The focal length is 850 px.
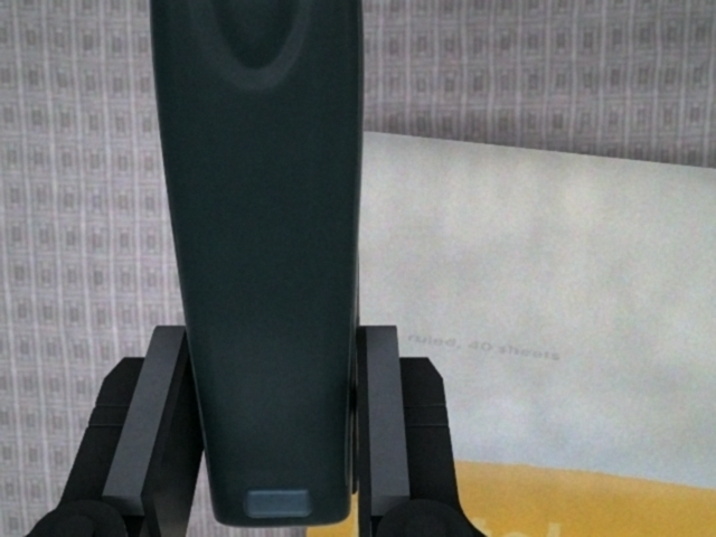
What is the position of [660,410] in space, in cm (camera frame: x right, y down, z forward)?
(9.0, 4.2, 25.2)

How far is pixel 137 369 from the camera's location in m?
0.136

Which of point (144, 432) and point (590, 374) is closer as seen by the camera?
point (144, 432)

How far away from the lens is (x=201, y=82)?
11.5 centimetres

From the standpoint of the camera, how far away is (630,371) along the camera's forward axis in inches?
9.86

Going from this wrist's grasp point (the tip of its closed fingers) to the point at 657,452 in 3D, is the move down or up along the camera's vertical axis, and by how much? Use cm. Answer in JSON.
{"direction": "down", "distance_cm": 3.5}

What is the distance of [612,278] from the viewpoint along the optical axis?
245mm

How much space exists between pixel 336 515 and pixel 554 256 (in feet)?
0.416

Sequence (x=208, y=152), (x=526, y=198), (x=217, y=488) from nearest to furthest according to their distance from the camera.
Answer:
(x=208, y=152), (x=217, y=488), (x=526, y=198)

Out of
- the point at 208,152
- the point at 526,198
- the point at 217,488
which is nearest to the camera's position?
the point at 208,152

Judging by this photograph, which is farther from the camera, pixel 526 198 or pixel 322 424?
pixel 526 198

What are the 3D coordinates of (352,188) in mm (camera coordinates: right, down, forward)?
(-1, -11, 121)

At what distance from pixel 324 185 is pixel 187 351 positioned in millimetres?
36

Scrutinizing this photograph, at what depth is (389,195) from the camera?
0.241m

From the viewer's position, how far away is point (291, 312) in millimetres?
124

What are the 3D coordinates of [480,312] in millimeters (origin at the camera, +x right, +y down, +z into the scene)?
(36, 13, 248)

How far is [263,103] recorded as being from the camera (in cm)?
11.6

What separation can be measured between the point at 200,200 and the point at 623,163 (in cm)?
15.4

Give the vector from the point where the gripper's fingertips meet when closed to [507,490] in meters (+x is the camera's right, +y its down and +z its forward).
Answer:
(0.058, 0.047, 0.115)

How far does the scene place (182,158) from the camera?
0.118m

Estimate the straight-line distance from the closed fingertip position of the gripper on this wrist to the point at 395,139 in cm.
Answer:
11.3

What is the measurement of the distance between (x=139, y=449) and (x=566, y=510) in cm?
17.5

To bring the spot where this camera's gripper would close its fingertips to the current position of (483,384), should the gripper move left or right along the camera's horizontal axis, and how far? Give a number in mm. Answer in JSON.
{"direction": "right", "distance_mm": 51}

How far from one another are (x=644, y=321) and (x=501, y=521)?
7.4 centimetres

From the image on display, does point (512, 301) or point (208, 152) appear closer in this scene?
point (208, 152)

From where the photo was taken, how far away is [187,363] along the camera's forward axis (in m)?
0.132
